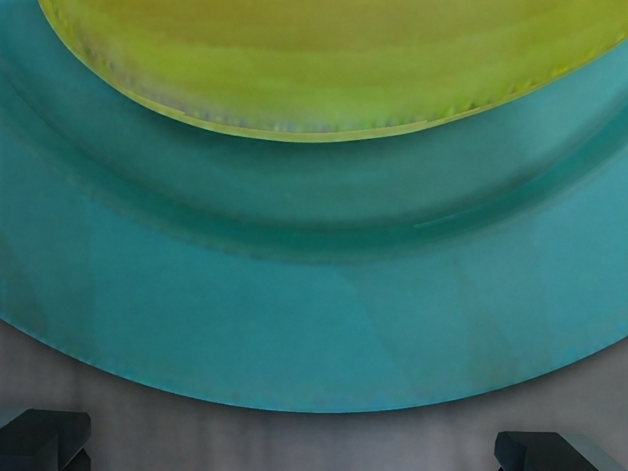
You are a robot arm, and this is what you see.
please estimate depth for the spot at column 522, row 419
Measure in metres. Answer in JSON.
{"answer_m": 0.101}
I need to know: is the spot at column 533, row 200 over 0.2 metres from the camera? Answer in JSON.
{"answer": false}
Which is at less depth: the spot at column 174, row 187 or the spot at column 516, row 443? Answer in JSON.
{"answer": "spot at column 516, row 443"}
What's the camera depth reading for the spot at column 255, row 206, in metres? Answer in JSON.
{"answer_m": 0.096}
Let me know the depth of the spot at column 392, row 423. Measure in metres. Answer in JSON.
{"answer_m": 0.101}
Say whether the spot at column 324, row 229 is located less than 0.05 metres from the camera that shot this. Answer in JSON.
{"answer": false}
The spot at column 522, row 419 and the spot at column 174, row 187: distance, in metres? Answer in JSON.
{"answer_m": 0.094}
